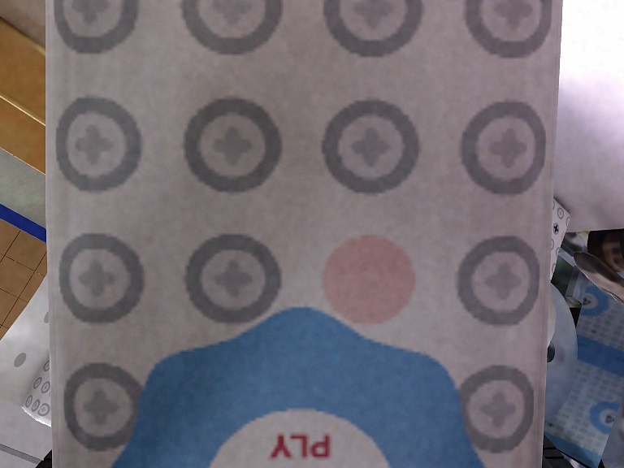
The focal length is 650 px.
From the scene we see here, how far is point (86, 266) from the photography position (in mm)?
99

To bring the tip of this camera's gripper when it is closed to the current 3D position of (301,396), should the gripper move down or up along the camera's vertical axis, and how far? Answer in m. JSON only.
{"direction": "up", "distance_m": 0.023}

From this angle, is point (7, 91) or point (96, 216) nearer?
point (96, 216)

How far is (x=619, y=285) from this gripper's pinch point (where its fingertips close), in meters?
0.767

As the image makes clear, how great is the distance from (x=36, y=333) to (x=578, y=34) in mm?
650

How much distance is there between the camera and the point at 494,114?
9.8cm

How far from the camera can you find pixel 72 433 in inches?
4.03

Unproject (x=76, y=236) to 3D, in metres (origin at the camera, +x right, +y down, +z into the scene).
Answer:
(-0.036, 0.000, 0.099)

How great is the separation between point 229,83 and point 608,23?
51.1 cm

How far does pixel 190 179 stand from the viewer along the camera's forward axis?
9.8 centimetres

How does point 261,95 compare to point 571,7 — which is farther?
point 571,7

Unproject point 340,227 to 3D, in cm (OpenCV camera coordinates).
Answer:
(0.4, -0.1, 9.9)

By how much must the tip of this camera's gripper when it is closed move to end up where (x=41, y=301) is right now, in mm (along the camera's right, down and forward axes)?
(-310, 30, 600)

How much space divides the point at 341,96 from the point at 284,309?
34 mm

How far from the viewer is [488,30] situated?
0.316ft

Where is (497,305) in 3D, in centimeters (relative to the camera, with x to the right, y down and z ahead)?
(2.9, 1.1, 10.0)

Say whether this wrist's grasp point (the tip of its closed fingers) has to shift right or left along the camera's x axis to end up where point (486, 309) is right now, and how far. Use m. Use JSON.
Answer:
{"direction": "right", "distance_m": 0.029}

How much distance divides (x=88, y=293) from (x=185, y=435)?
2.7 centimetres

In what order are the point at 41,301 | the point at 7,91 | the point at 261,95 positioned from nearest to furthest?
1. the point at 261,95
2. the point at 41,301
3. the point at 7,91

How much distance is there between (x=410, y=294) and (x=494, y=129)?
28mm

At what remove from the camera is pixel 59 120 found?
0.321 ft

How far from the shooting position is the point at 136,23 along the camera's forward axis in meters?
0.095

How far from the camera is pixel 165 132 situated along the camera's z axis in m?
0.097

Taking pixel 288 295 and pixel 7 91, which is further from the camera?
pixel 7 91

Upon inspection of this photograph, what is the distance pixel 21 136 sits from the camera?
1274 mm

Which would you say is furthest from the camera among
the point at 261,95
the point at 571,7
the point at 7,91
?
the point at 7,91

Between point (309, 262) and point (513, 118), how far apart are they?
0.038 m
